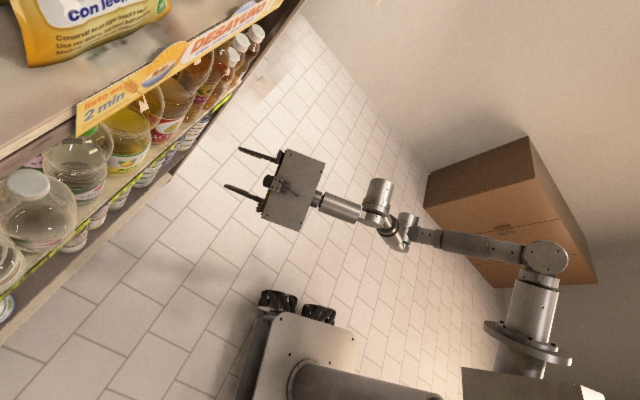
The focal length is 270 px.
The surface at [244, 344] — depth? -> about 1278 millimeters
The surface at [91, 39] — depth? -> about 155 millimeters
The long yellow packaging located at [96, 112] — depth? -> about 173 millimeters
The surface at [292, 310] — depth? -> about 1290 millimeters
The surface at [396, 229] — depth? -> about 695 millimeters
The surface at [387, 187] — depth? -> about 574 millimeters
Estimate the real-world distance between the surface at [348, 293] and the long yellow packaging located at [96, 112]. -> about 1777 millimeters
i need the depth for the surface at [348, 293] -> about 1787 millimeters
